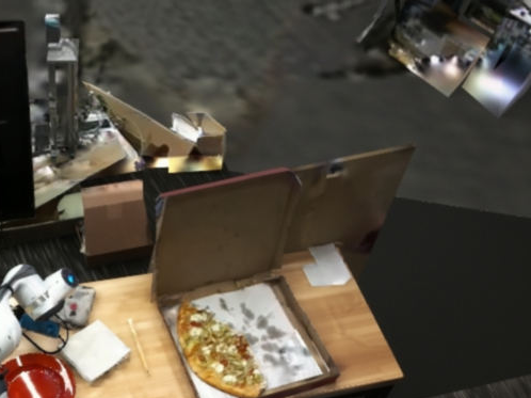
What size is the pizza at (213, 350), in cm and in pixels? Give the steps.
Physical span ≈ 36.2 cm
Opposite edges: (177, 326), (267, 386)
Span in pixels = √((267 - 177)² + (386 - 326)²) = 108 px
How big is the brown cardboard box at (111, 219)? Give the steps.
Physical span ≈ 39.7 cm
Opposite edges: (105, 184), (119, 262)
Span in pixels = √((119 - 105)² + (262 - 184)²) = 79 px
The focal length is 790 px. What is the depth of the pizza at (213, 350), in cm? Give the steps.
Distance from the camera = focal length · physical span / span in pixels = 790 · 36.2 / 108 = 264.8 cm
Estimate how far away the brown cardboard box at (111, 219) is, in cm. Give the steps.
Distance from the camera = focal length · physical span / span in pixels = 790 · 39.7 / 79 = 397.0 cm
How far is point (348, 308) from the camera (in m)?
2.808
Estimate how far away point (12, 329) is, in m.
2.097
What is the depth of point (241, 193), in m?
2.585
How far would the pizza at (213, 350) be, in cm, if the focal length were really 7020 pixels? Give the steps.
Distance from the camera = focal length · physical span / span in pixels = 7020 · 36.2 / 108 = 2353.0 cm
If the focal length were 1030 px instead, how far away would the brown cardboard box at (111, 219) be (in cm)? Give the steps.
Distance from the camera = focal length · physical span / span in pixels = 1030 · 39.7 / 79 = 517.6 cm
